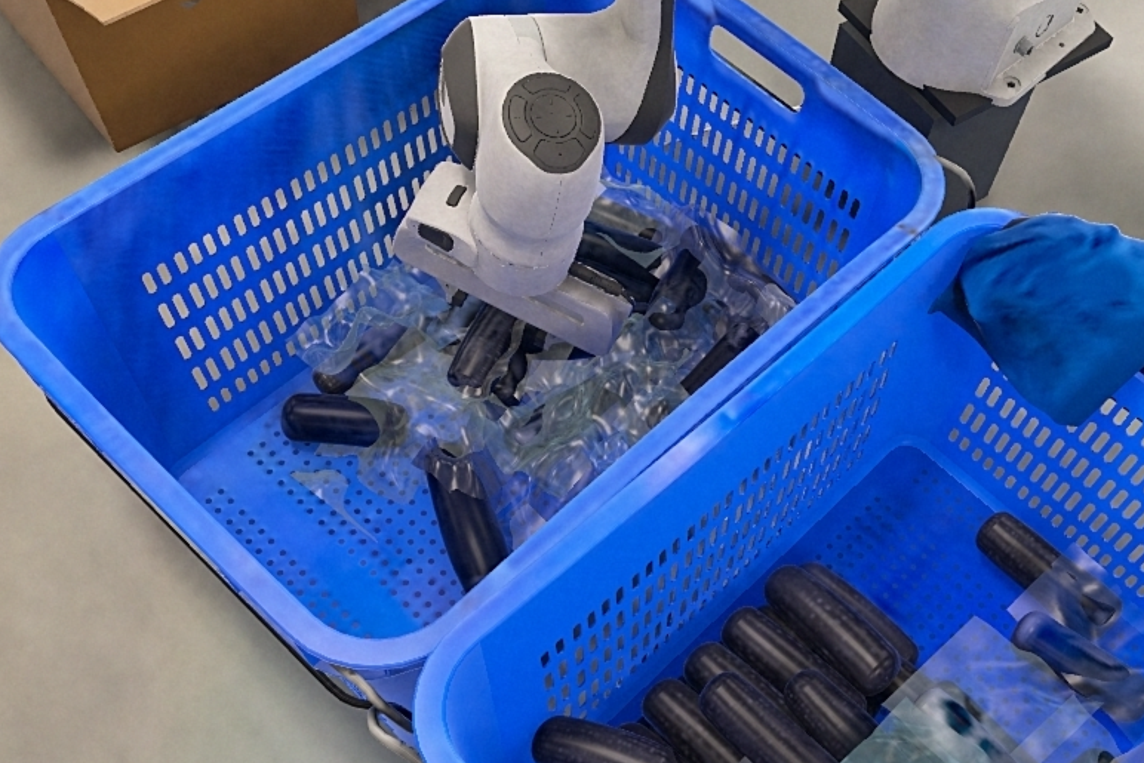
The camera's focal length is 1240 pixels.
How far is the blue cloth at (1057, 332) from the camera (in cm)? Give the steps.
Physical span: about 13.9 cm
Edge pixels: (1011, 384), (1140, 240)
Span in the image = sqrt((1140 - 1011)^2 + (384 - 240)^2) = 193 px
Distance from the camera = focal length * physical span / span in the image = 1240 * 13.9 / 193 = 89.3 cm
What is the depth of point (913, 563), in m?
1.114
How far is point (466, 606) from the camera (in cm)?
74.3
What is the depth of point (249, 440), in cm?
110.2
